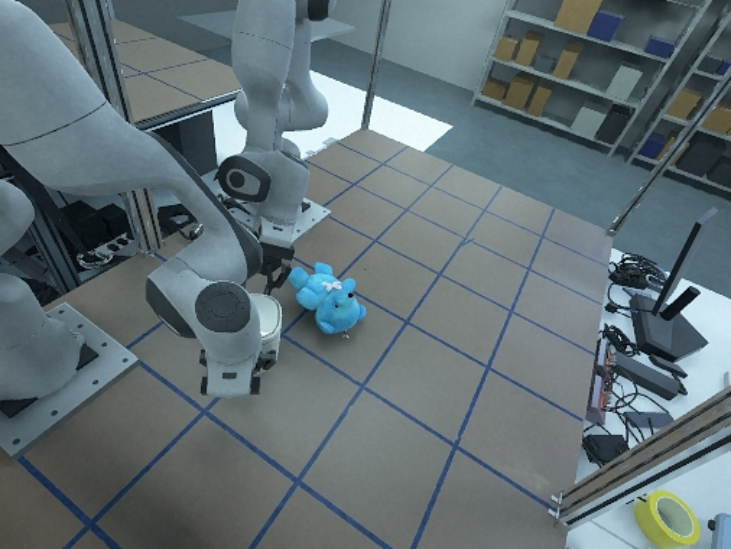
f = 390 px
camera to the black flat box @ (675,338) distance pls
127.4 cm

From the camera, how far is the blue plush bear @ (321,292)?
99.1 cm

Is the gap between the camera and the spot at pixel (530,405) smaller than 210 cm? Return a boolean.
true

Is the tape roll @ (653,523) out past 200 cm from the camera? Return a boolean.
false

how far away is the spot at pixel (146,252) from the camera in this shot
107.8 cm

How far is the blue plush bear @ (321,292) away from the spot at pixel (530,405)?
58.2 cm

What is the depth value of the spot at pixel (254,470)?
75.4 cm

